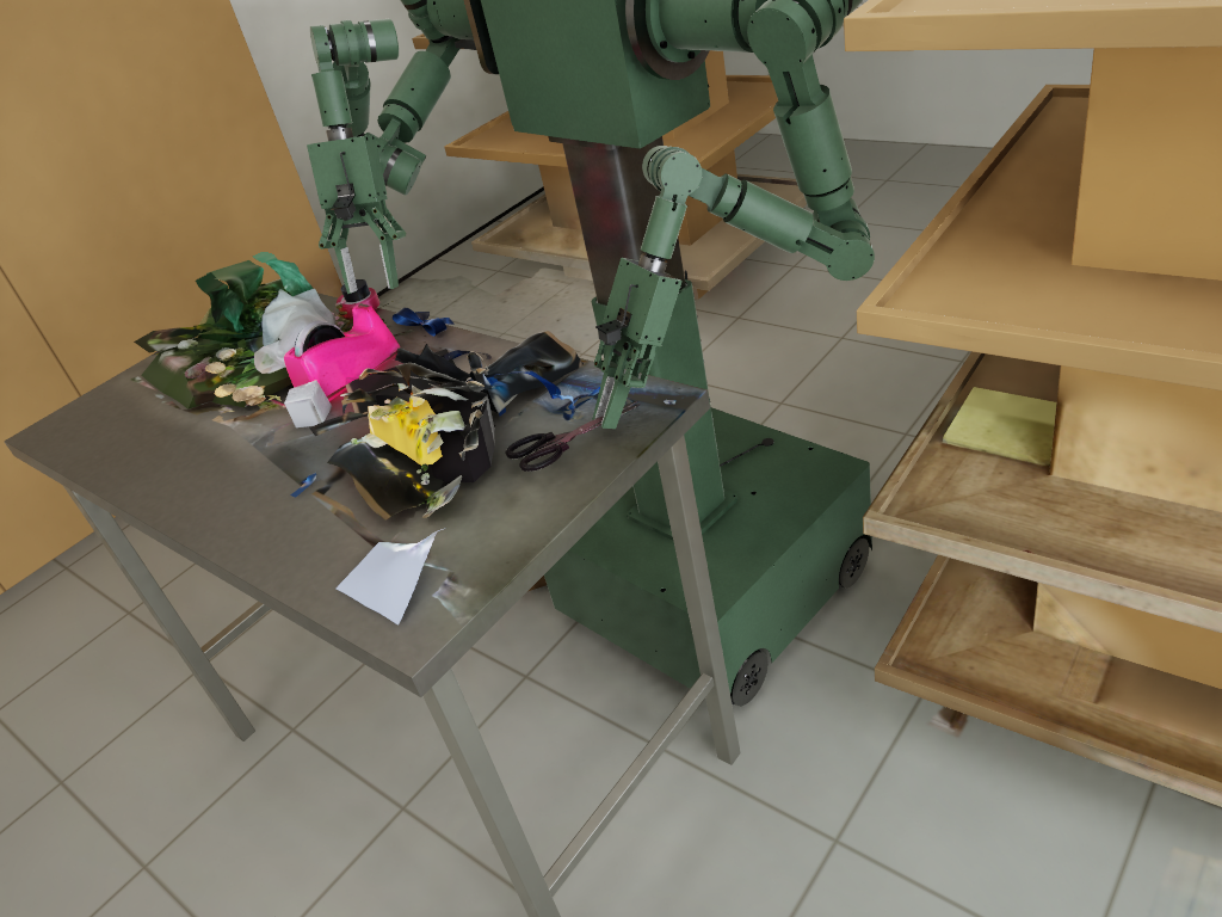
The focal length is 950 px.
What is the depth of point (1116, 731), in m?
1.595
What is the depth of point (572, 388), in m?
1.496
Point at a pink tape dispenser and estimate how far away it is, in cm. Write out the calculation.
Position in the image: (369, 328)
Edge pixels: (293, 384), (385, 323)
Size in pixels = √((385 - 293)² + (384 - 323)²) = 110 px
Real size ≈ 19.0 cm
Distance from the camera = focal length × real size / size in pixels = 950 × 19.0 / 110 = 164.1 cm
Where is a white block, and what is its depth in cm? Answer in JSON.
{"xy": [309, 411], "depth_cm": 153.9}
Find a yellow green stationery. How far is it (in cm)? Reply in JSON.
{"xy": [1031, 431], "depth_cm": 163.5}
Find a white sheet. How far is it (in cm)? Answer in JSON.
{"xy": [388, 574], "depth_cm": 119.6}
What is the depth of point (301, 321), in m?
1.656
